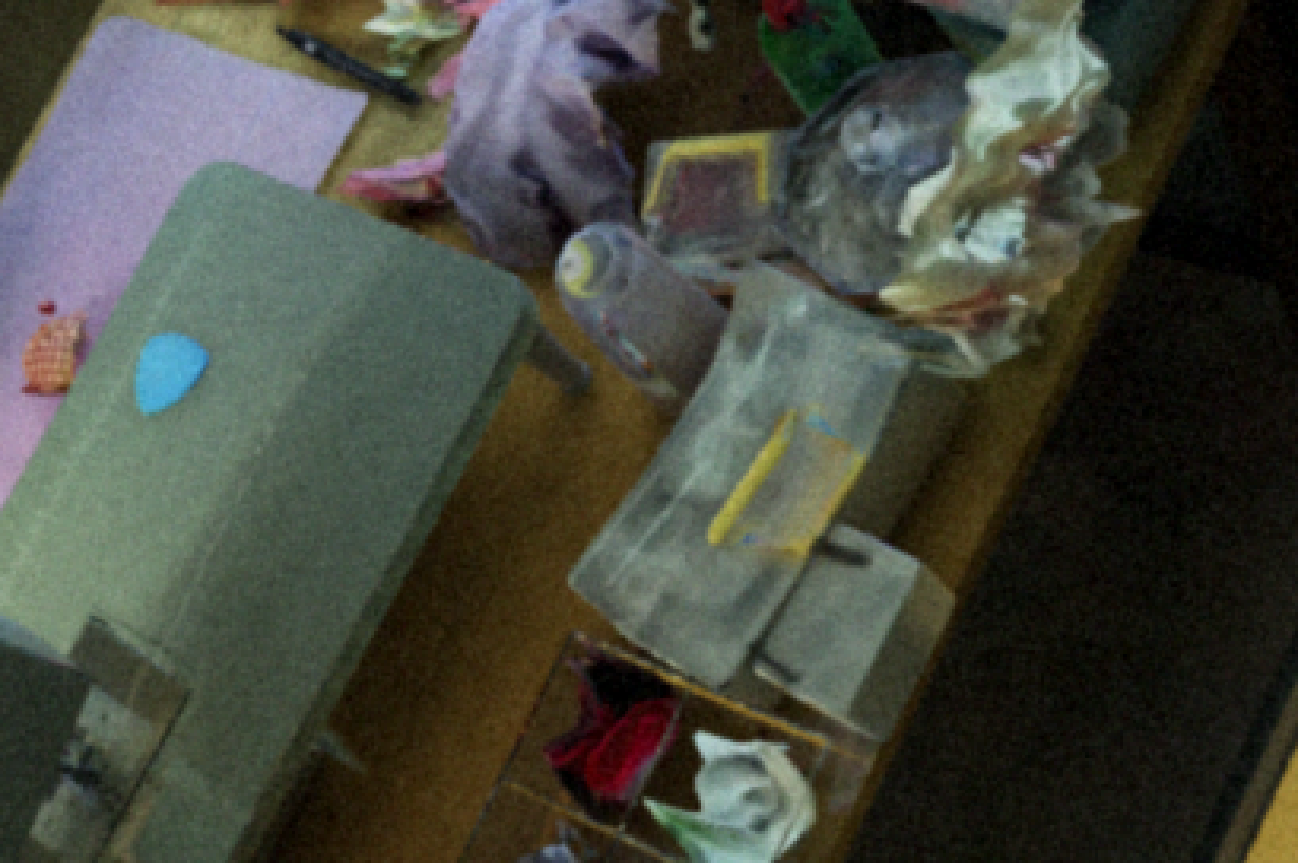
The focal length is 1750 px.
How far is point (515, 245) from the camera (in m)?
0.952
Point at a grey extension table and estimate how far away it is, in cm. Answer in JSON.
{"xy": [439, 328], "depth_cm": 85.1}
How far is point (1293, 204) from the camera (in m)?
1.147
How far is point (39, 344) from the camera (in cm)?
104.7
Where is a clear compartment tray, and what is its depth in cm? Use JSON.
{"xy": [483, 858], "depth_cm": 81.2}
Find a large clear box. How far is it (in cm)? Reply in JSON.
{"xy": [725, 467], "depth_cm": 80.1}
